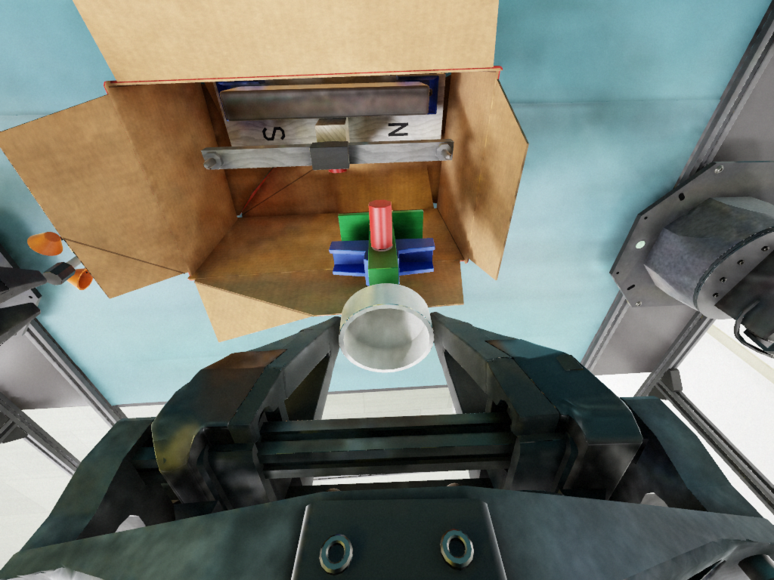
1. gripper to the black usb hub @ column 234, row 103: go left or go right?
Left.
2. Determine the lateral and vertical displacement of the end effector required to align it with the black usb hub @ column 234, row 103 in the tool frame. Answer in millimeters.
Left 114 millimeters, up 109 millimeters.
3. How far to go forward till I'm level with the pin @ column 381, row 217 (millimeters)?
41 millimeters.
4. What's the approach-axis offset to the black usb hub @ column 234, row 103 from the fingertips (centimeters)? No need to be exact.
15 centimeters.
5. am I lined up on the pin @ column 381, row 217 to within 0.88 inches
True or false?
False.
